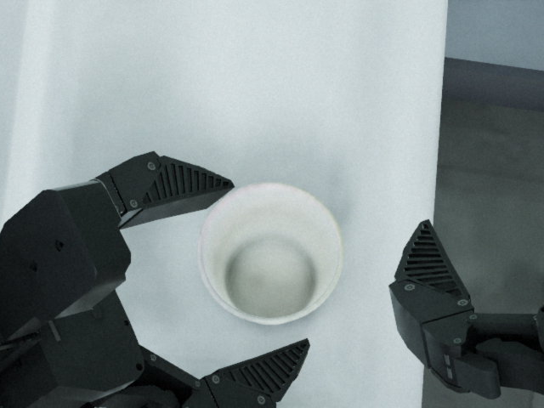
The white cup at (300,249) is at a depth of 40.5 inches.
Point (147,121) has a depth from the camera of 41.5 inches.
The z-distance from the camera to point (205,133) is 41.4 inches.
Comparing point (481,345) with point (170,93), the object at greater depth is point (170,93).
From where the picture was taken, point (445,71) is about 70.2 inches away.
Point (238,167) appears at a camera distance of 41.2 inches.
